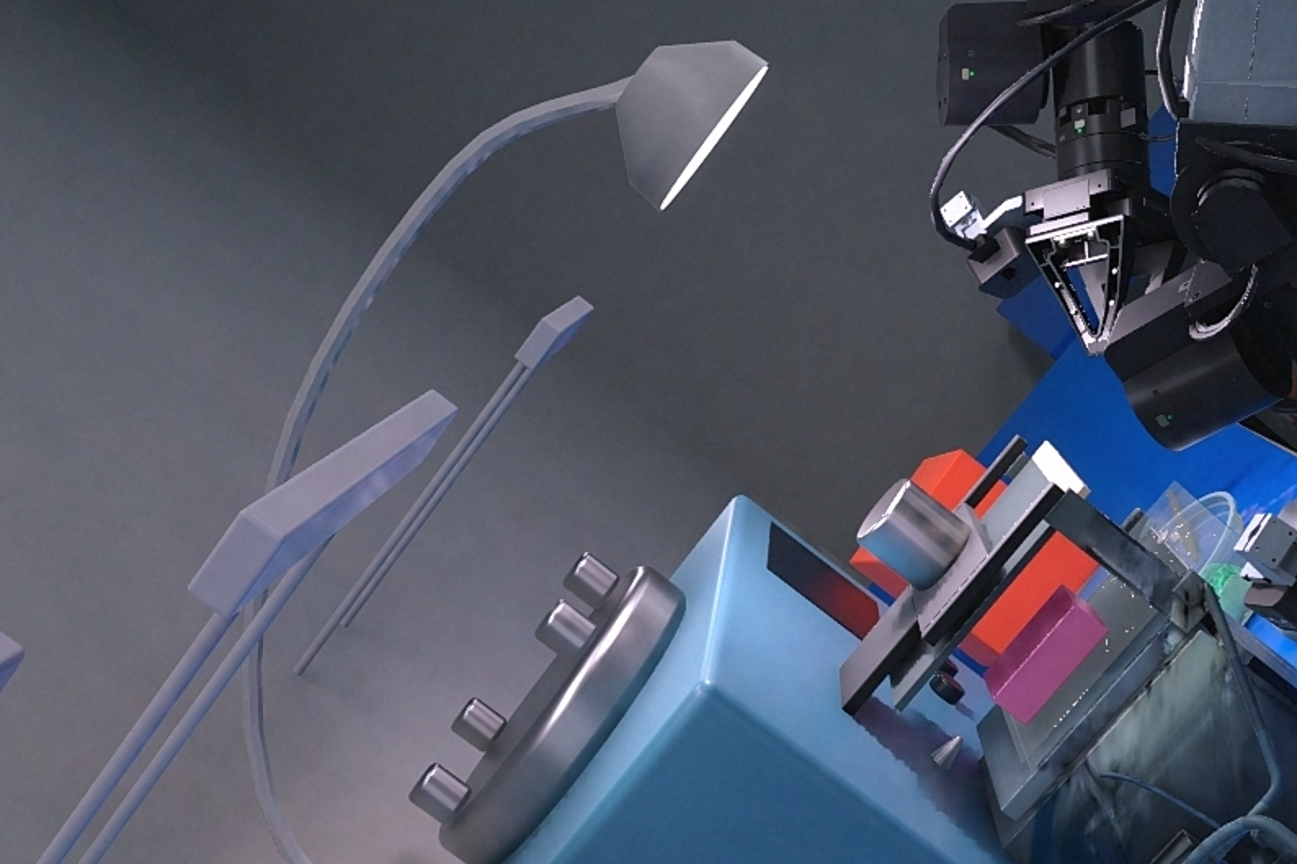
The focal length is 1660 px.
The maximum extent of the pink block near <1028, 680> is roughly 8 centimeters.
